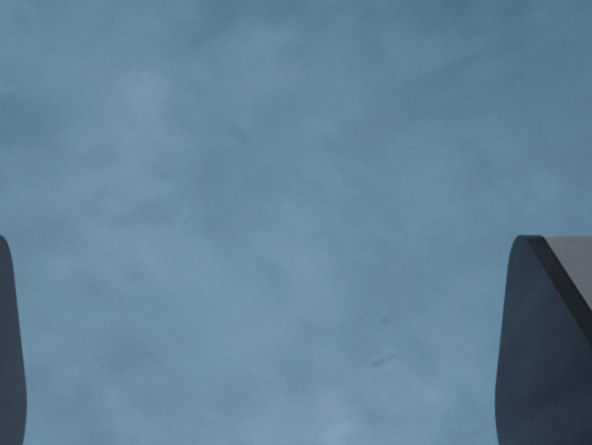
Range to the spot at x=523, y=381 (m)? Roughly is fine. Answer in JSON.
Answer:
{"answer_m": 0.09}
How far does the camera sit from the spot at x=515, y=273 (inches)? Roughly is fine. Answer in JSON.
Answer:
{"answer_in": 4}
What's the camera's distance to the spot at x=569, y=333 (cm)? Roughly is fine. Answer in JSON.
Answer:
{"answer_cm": 8}
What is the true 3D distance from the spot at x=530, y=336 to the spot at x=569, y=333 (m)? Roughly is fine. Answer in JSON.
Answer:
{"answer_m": 0.01}
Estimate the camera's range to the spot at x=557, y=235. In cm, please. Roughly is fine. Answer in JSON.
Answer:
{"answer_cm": 9}
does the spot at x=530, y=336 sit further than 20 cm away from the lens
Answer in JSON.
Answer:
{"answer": false}
